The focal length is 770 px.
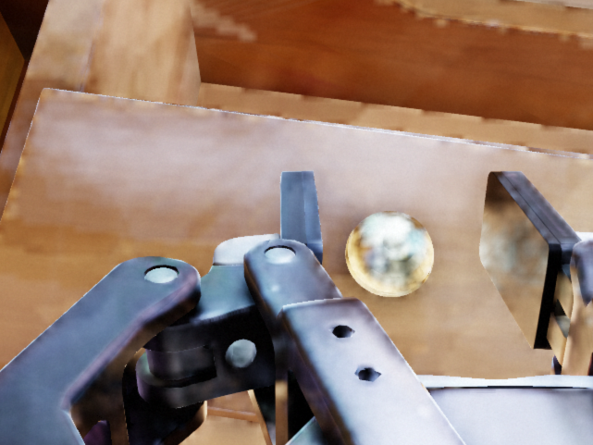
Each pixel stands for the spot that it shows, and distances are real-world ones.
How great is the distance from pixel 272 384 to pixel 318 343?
0.036 m

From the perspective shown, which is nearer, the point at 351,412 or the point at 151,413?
the point at 351,412

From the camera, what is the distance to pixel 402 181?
20.7 cm

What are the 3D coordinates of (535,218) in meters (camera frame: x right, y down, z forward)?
(0.044, -0.001, 0.140)

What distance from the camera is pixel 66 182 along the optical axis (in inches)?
8.06

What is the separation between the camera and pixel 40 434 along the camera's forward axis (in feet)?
0.270

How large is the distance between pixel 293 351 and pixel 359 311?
10 millimetres

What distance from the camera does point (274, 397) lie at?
0.124 meters

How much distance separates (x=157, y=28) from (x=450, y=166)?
170 millimetres

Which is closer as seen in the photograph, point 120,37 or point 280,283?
point 280,283

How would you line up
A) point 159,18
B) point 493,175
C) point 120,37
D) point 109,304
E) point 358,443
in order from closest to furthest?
point 358,443, point 109,304, point 493,175, point 120,37, point 159,18

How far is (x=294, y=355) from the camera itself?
3.65 inches

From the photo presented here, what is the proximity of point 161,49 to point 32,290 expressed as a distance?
174 mm

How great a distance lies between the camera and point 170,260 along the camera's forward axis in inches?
4.67

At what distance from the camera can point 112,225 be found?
200 mm

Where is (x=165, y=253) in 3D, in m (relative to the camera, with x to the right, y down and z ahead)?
(-0.034, 0.008, 0.197)

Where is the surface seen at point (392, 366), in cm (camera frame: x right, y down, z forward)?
(1.1, 1.6, 8.7)

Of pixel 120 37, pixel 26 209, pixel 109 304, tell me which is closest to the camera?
pixel 109 304

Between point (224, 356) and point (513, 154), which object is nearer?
point (224, 356)

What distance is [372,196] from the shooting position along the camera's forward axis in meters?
0.205

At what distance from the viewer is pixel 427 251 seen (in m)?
0.182

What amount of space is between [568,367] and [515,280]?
3.2 cm

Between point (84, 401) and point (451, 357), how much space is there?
117 mm
